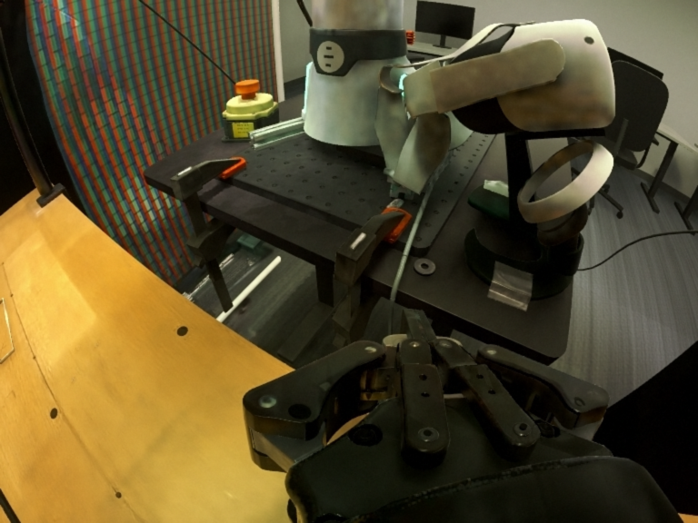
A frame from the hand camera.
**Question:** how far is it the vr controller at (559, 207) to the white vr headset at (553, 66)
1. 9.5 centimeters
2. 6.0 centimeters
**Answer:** 1.

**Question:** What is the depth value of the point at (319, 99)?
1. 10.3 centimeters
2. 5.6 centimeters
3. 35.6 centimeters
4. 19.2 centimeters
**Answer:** 3.

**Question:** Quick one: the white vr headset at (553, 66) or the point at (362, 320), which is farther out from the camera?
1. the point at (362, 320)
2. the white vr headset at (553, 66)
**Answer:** 1.

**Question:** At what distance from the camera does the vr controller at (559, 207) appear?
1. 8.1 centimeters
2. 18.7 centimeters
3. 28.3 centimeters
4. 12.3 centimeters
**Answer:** 2.

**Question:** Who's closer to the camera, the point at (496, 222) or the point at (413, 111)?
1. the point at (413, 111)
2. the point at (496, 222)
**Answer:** 1.

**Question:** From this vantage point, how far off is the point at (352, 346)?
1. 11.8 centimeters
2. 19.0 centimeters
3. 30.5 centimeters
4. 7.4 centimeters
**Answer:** 1.

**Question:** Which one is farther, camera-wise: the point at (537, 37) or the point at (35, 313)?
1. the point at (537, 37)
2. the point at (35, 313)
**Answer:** 2.

